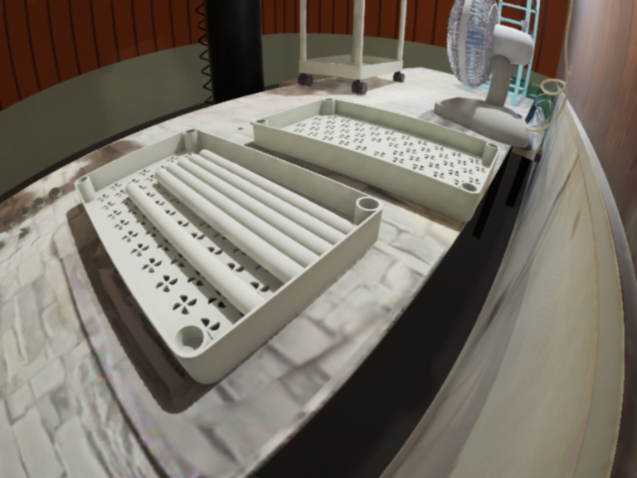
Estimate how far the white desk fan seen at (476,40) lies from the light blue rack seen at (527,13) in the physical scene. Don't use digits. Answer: seventeen inches
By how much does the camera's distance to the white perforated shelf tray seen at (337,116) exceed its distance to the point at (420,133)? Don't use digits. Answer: two inches
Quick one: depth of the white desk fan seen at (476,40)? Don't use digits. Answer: fourteen inches
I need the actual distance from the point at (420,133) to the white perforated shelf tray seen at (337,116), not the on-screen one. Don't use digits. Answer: five inches
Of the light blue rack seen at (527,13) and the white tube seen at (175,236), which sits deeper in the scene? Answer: the light blue rack
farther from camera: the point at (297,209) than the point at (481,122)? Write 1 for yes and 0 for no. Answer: 0
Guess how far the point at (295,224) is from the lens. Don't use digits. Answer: eight inches
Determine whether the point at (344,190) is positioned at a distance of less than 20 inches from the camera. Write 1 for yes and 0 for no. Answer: 1
